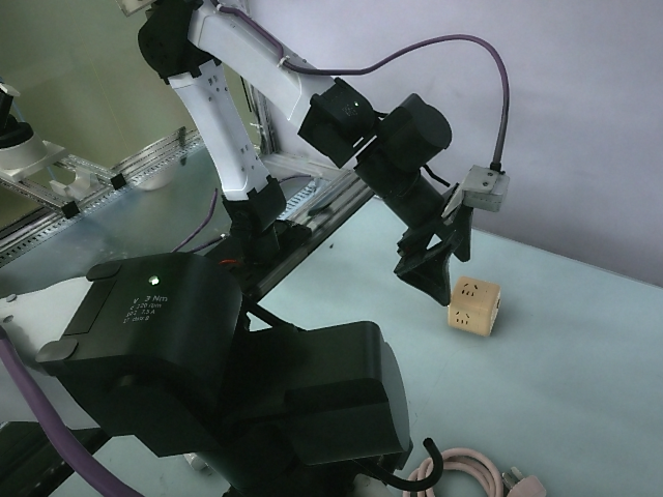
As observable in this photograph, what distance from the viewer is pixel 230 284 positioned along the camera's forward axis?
0.260 m

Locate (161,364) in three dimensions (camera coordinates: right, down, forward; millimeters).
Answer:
(-70, 48, 209)

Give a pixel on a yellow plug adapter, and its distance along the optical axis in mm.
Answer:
(465,311), 681 mm

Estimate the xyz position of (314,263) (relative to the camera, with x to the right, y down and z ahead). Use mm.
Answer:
(-29, 26, 863)

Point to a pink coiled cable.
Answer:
(494, 484)

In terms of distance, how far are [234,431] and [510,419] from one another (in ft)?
1.453

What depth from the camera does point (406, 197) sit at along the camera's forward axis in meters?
0.606

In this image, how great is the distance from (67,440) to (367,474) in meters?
0.217

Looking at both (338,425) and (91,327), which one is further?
(338,425)

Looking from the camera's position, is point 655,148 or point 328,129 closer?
point 328,129

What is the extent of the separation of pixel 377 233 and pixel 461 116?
0.243 meters

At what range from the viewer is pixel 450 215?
58.8 centimetres

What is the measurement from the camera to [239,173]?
739 mm

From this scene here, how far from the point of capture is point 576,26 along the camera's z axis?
666mm

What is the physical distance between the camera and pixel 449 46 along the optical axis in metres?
0.788

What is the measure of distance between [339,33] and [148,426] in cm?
82.1

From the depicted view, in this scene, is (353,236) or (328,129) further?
(353,236)

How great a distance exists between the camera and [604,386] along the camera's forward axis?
62.0 cm

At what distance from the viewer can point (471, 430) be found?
1.958ft
